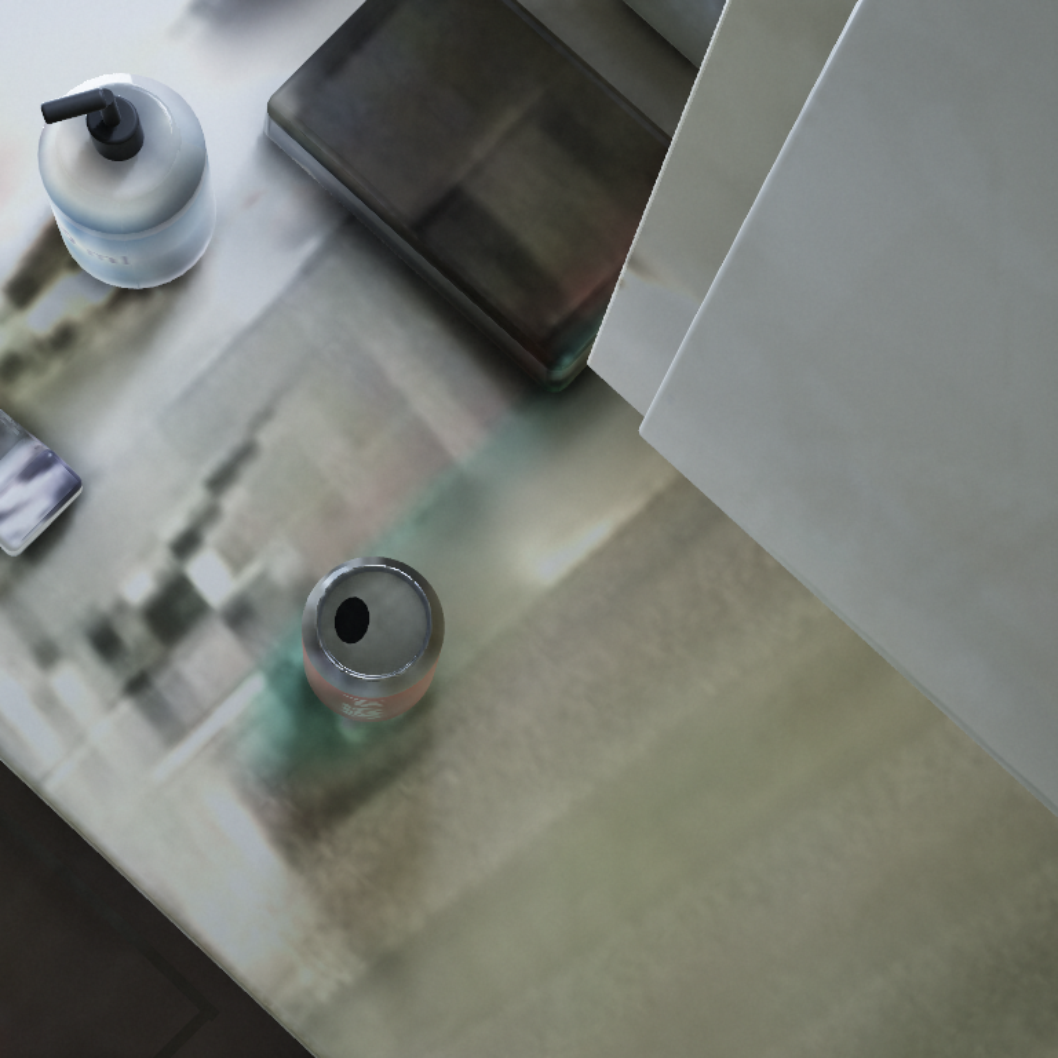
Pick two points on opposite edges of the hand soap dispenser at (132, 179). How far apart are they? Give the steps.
True size ≈ 7.8 cm
Edges: (51, 207), (207, 154)
Size in the image = √((207 - 51)² + (207 - 154)²) = 165 px
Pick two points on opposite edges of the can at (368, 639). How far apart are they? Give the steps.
True size ≈ 6.5 cm
Edges: (302, 639), (443, 639)
Size in the image = 443 - 302 = 141 px
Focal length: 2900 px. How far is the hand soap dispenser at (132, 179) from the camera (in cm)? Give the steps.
Distance from the camera = focal length · true size / size in the image = 2900 · 7.8 / 165 = 137.1 cm
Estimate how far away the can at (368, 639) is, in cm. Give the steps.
Distance from the camera = focal length · true size / size in the image = 2900 · 6.5 / 141 = 133.7 cm
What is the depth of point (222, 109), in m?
1.49
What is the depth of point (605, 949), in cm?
141.4
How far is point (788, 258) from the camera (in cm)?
80.4
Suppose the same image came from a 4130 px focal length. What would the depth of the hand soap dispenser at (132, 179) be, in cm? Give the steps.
Distance from the camera = focal length · true size / size in the image = 4130 · 7.8 / 165 = 195.2 cm
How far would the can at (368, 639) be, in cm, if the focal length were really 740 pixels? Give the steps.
Distance from the camera = focal length · true size / size in the image = 740 · 6.5 / 141 = 34.1 cm
